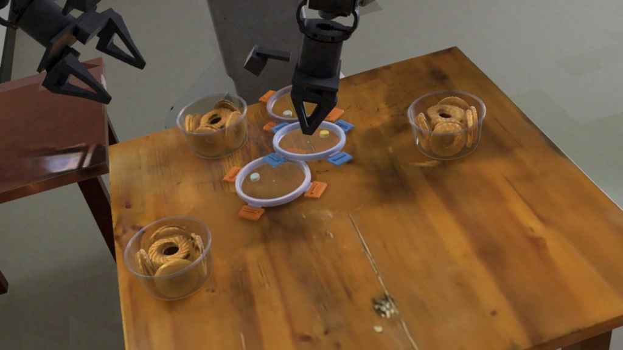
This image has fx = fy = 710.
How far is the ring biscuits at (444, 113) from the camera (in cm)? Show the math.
Actual span ≈ 6.2 cm
Edges: (425, 115), (464, 113)
Span in the image = √((464 - 425)² + (115 - 113)²) = 39 px
Distance from the camera = focal length · actual span / span in the image = 710 · 6.2 / 39 = 112.9 cm
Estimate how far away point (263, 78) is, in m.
1.471
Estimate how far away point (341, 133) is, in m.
1.158
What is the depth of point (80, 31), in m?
0.937
